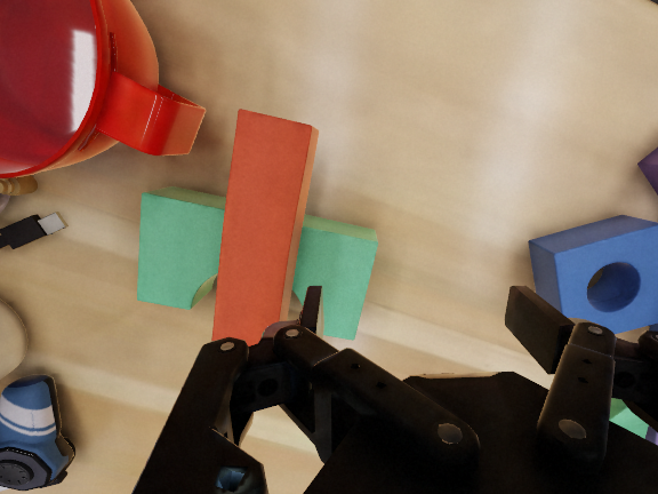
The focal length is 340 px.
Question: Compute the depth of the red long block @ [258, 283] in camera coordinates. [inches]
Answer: 7.6 in

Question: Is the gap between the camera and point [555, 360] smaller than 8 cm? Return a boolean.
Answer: false

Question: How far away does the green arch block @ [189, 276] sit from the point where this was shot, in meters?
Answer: 0.236 m

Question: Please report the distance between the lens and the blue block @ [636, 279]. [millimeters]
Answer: 216 mm

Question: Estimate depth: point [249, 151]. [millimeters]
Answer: 174 mm

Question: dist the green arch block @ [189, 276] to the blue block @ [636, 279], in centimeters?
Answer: 31.0 cm

